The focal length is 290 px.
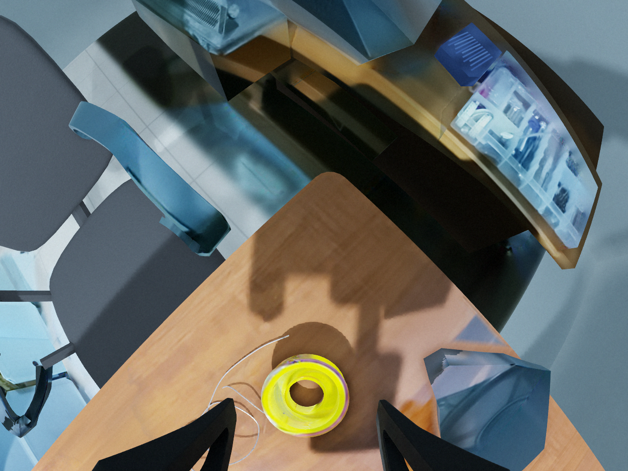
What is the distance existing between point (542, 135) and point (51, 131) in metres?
0.848

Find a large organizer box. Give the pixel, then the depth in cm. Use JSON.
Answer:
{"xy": [538, 171], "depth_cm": 32.1}

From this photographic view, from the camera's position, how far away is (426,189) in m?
0.876

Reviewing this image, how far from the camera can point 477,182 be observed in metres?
0.665

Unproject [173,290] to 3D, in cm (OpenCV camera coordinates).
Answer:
(-25.3, 9.8, 47.1)

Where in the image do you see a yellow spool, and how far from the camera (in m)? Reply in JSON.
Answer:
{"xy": [328, 381], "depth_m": 0.155}

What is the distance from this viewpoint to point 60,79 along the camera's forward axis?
308 mm

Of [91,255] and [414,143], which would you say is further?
[414,143]

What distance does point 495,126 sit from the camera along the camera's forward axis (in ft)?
1.098

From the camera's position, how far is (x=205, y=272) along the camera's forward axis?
480 mm

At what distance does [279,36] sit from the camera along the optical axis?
1.239 ft

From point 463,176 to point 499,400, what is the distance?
26.61 inches

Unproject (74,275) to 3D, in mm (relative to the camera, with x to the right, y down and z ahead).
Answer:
(-519, 88, 471)

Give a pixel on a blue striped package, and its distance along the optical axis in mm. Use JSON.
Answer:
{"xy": [463, 66], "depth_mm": 389}

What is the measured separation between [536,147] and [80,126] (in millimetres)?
689

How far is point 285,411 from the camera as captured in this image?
0.150m

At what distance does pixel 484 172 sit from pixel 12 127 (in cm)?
78.1

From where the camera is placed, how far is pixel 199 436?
7.6cm

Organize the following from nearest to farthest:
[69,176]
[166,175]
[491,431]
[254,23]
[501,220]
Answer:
1. [491,431]
2. [166,175]
3. [254,23]
4. [69,176]
5. [501,220]

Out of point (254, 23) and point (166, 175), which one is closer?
point (166, 175)
